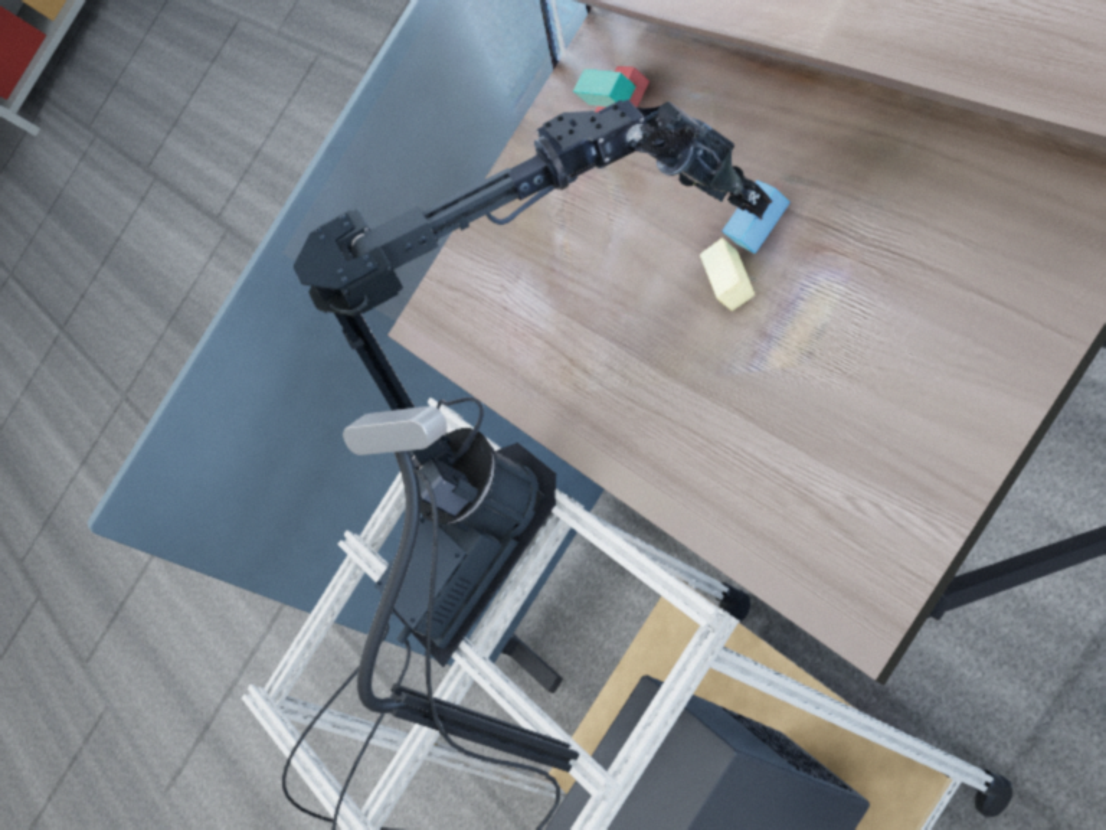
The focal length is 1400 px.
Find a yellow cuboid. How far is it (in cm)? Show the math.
Position in the image: (730, 284)
Edges: (714, 243), (739, 305)
Span in the image = sqrt((739 - 714)^2 + (305 - 243)^2) = 67 px
Physical span: about 6.7 cm
Distance from the camera = focal length * physical span / span in the image = 1400 * 6.7 / 67 = 140.0 cm
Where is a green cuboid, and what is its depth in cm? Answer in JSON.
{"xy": [604, 85], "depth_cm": 150.7}
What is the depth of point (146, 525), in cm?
182.7
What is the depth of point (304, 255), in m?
1.189
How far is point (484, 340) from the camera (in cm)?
156.5
